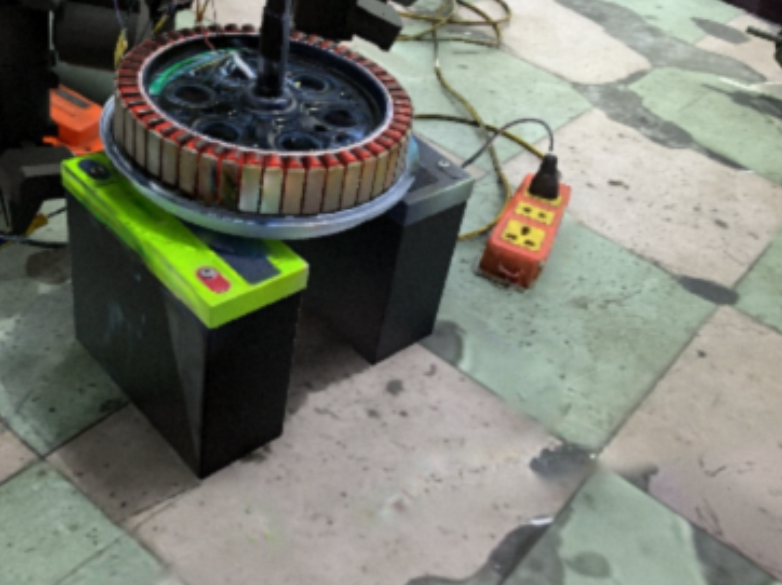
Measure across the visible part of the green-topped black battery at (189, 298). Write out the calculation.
Real span ≈ 23.2 cm
Endpoints: (68, 160), (284, 407)
Apparent span = √((284 − 68)² + (407 − 160)²) = 328 px
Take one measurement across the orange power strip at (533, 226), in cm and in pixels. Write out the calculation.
Real span ≈ 5.9 cm
Endpoints: (503, 213), (556, 236)
Apparent span = √((556 − 503)² + (236 − 213)²) = 58 px
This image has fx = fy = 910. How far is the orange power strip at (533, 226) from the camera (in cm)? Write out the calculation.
Distance = focal length × real span / apparent span = 910 × 5.9 / 58 = 92.6 cm
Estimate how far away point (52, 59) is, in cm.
105.5
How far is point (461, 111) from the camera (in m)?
1.162
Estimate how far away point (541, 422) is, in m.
0.765
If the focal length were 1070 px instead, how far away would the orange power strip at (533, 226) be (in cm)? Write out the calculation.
Distance = focal length × real span / apparent span = 1070 × 5.9 / 58 = 108.8 cm
